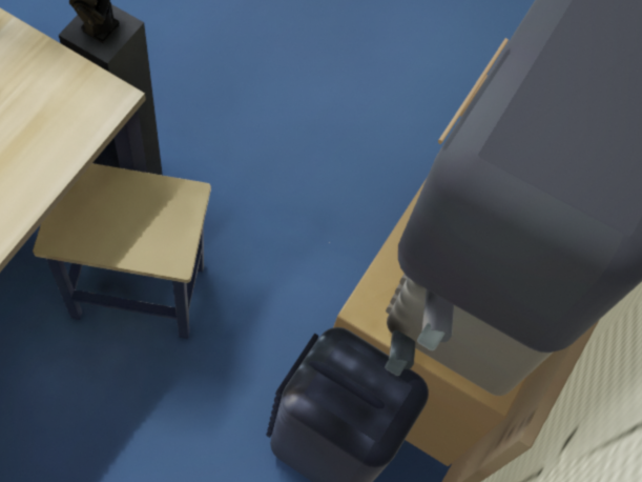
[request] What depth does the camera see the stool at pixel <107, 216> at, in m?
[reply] Around 2.10 m
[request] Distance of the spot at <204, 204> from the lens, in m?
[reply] Around 2.14 m
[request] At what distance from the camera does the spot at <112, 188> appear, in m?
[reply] Around 2.13 m
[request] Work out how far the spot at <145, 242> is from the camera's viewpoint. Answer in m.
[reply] Around 2.08 m
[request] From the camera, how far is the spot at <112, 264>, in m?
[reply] Around 2.04 m
